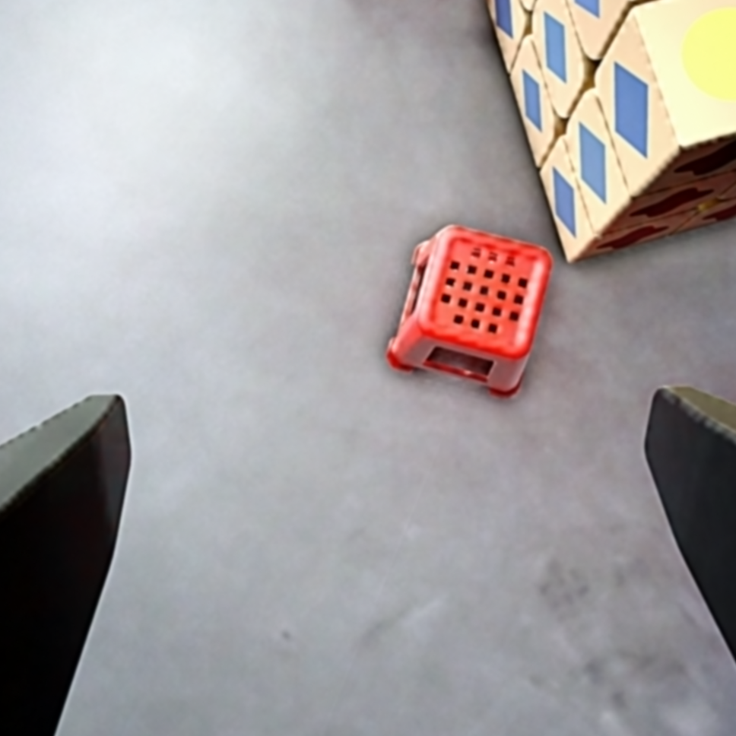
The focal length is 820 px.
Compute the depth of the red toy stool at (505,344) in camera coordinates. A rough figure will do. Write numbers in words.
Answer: eight inches
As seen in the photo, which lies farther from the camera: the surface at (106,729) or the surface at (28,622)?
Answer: the surface at (106,729)
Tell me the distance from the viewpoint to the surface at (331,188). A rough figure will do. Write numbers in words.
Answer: ten inches
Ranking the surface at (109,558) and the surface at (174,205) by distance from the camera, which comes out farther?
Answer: the surface at (174,205)
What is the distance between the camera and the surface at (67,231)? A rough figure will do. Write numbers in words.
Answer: ten inches
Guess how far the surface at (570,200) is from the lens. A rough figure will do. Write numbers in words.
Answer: nine inches
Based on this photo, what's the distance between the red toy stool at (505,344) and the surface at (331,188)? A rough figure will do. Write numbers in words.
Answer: three inches
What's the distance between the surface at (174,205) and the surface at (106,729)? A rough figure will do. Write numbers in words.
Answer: six inches
